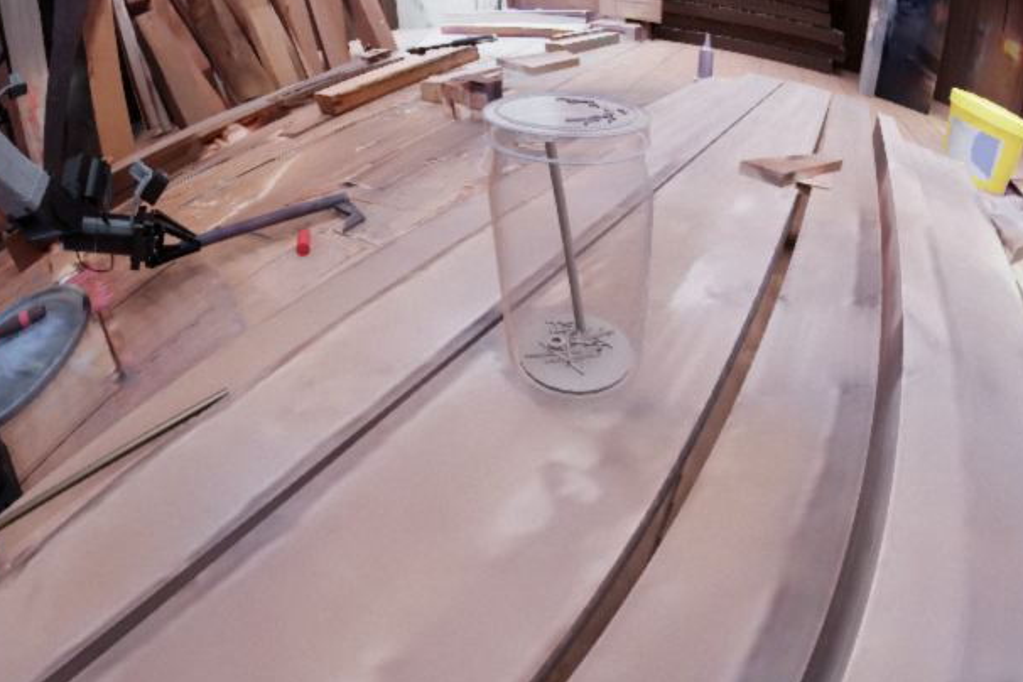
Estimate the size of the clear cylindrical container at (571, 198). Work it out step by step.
Real size ~ 16.8 cm
Edges: (565, 91), (572, 398)
Size in pixels = sqrt((572 - 565)**2 + (398 - 91)**2) = 307 px
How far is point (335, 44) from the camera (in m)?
1.69
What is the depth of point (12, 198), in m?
0.36
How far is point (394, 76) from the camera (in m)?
1.32
